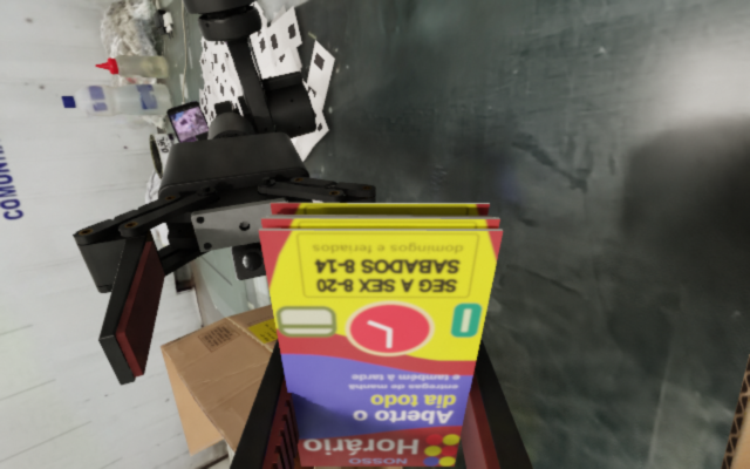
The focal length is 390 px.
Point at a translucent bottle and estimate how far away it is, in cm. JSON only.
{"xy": [103, 96], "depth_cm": 97.4}
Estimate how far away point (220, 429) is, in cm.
47.3
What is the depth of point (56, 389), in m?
1.24
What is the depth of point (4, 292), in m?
1.10
